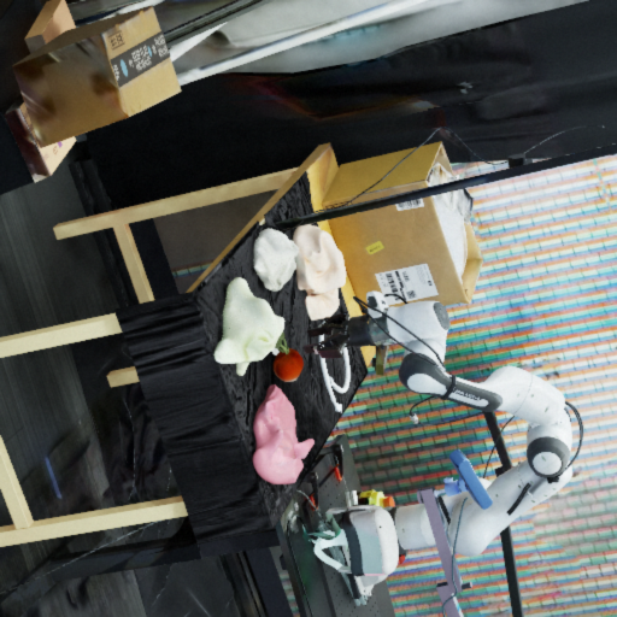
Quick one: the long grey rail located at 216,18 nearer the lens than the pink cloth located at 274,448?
no
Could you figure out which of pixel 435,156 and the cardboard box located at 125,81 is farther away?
pixel 435,156
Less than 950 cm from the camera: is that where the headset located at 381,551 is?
yes
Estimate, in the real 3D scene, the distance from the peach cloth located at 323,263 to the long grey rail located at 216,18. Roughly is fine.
~75 cm
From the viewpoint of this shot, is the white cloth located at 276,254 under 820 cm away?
yes
